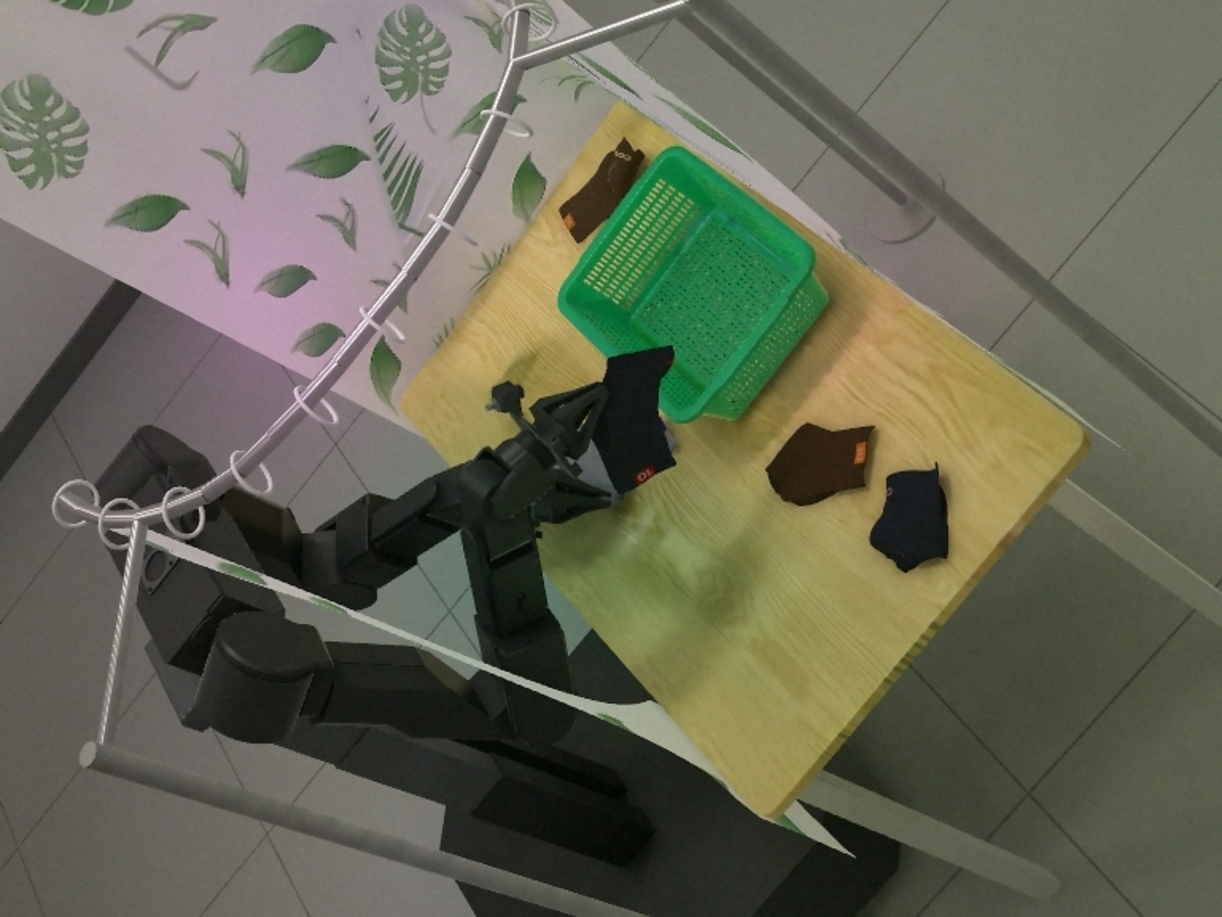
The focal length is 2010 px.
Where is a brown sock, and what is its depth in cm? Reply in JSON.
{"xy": [805, 470], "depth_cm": 248.4}
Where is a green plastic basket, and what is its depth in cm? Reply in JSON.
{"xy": [684, 400], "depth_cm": 257.4}
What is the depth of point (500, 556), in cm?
237.0
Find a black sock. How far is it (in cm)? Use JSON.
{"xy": [619, 432], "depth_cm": 239.5}
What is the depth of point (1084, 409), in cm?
315.5
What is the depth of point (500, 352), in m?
2.95
